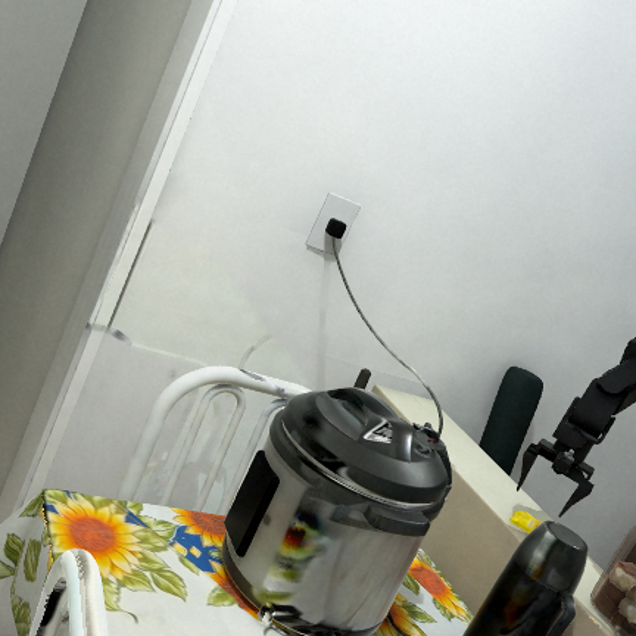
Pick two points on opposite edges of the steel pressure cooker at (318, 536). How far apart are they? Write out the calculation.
True size ~ 27.2 cm
Endpoints: (235, 497), (404, 577)
Size in pixels = sqrt((404 - 235)**2 + (577 - 497)**2) = 187 px
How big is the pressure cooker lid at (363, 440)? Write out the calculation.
True size ~ 26.0 cm
Endpoints: (288, 400), (446, 485)
Size in pixels = sqrt((446 - 288)**2 + (485 - 400)**2) = 179 px
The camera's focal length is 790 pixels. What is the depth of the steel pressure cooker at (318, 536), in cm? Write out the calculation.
Depth = focal length * true size / size in pixels = 790 * 27.2 / 187 = 114.9 cm
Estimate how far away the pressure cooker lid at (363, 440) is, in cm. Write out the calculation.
Depth = focal length * true size / size in pixels = 790 * 26.0 / 179 = 114.7 cm
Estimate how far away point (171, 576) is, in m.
1.12
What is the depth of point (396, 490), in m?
1.07
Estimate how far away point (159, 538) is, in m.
1.20
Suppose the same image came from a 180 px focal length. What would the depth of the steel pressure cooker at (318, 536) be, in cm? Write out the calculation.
Depth = focal length * true size / size in pixels = 180 * 27.2 / 187 = 26.2 cm
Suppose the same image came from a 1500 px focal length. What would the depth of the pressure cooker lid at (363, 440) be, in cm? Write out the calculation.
Depth = focal length * true size / size in pixels = 1500 * 26.0 / 179 = 217.9 cm
